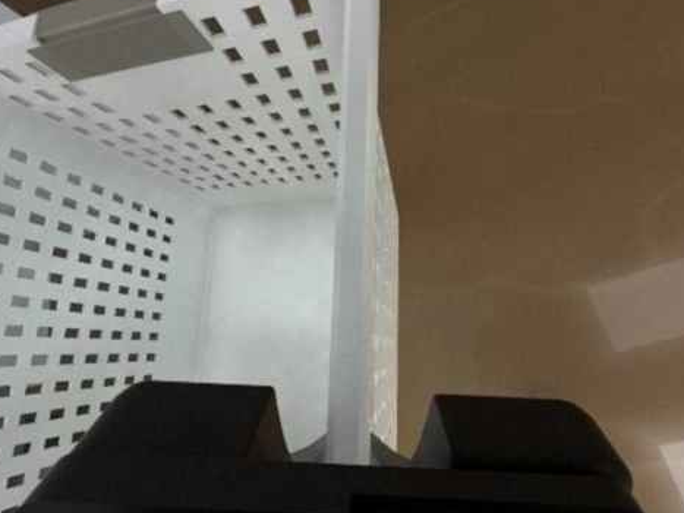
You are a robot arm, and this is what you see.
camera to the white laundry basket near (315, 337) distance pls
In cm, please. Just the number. 35.3
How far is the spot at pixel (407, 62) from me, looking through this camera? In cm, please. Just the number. 71.1
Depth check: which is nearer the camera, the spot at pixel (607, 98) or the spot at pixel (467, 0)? spot at pixel (607, 98)
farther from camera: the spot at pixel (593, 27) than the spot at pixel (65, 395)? yep
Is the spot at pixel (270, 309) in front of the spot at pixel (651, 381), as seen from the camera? yep
